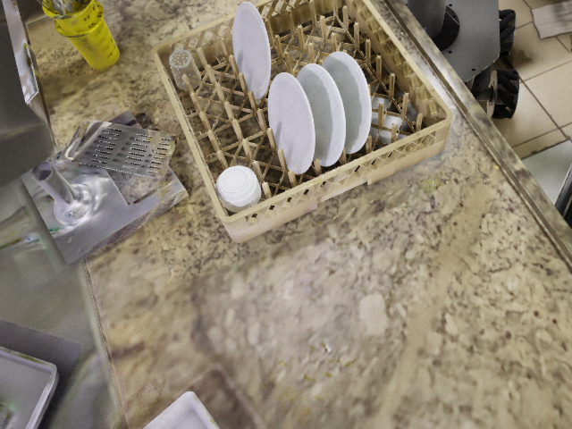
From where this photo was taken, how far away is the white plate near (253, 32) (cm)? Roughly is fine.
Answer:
117 centimeters.
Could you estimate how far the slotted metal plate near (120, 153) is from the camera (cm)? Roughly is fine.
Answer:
120 centimeters.
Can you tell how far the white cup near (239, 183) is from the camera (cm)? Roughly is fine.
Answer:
105 centimeters.
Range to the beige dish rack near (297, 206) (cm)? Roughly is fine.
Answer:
108 centimeters.
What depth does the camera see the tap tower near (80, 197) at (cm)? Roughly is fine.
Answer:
114 centimeters.
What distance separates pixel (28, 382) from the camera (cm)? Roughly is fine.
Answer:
103 centimeters.
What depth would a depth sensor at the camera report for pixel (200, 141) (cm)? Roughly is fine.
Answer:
123 centimeters.
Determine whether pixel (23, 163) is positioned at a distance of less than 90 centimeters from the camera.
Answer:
Nope.
